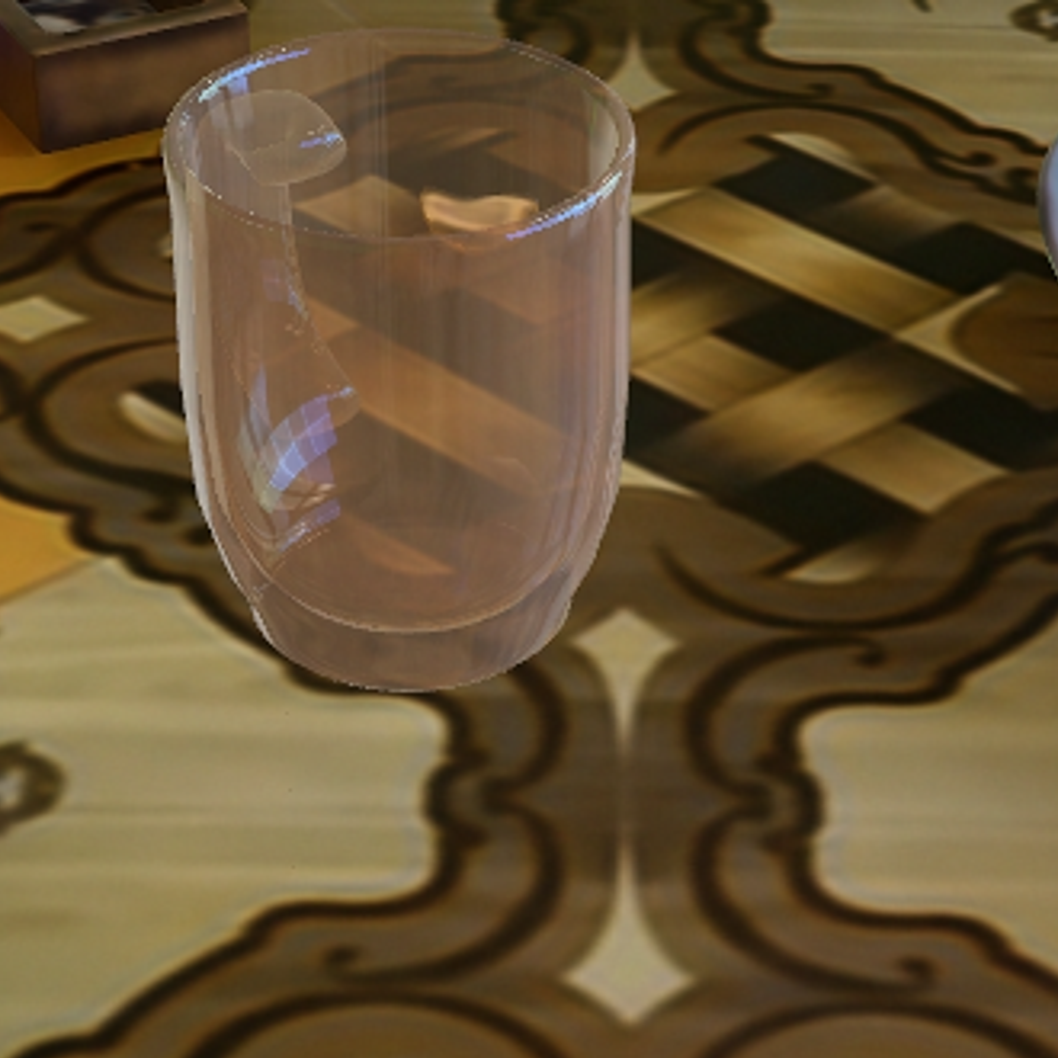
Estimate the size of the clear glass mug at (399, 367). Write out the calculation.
Actual size ≈ 11.2 cm
Edges: (399, 29), (399, 691)
Size in pixels = 691 - 29 = 662 px
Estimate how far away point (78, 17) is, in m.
0.72
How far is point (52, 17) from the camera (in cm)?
71.8
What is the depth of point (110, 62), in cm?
69.0
